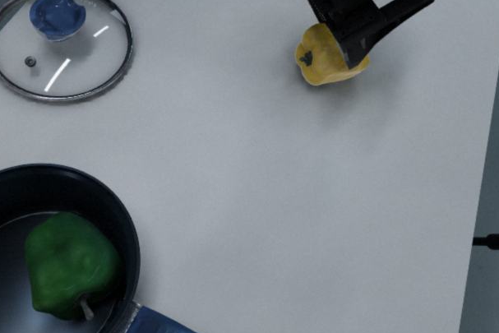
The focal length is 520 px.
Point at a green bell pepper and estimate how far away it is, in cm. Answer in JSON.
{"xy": [62, 289], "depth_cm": 41.5}
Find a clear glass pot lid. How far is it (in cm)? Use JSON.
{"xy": [83, 43], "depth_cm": 60.0}
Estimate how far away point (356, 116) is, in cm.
64.2
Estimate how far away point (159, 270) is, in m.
0.510
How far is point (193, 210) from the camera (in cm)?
54.7
